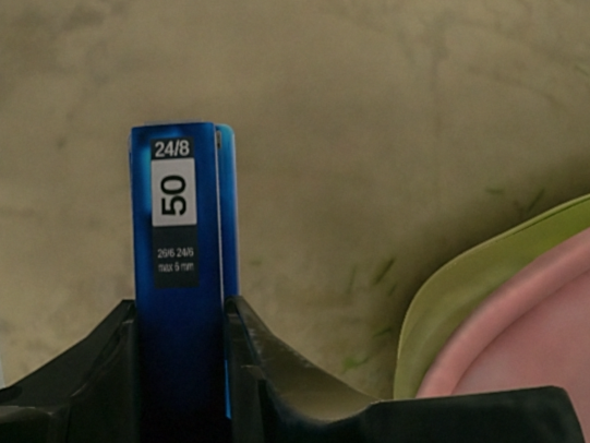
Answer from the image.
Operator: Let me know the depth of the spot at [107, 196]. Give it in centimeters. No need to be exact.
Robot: roughly 22 cm
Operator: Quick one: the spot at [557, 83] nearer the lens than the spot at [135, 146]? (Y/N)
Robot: N
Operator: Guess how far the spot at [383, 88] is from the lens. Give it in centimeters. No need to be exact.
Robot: roughly 23 cm
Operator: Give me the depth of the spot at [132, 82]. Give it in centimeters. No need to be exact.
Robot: roughly 21 cm
